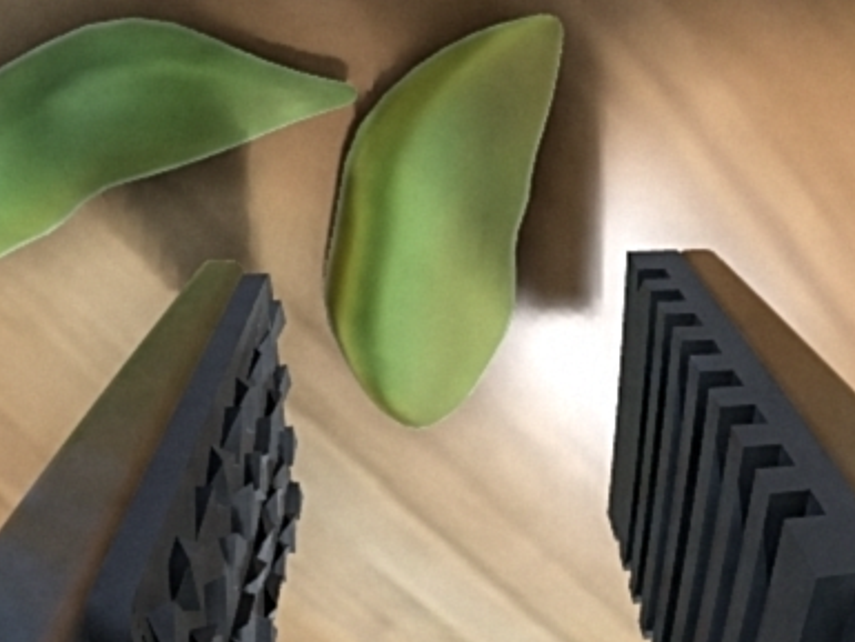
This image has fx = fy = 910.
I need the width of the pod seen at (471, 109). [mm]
17mm.
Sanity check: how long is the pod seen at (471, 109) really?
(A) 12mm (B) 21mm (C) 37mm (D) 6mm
C
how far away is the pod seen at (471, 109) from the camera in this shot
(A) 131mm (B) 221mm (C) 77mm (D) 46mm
C
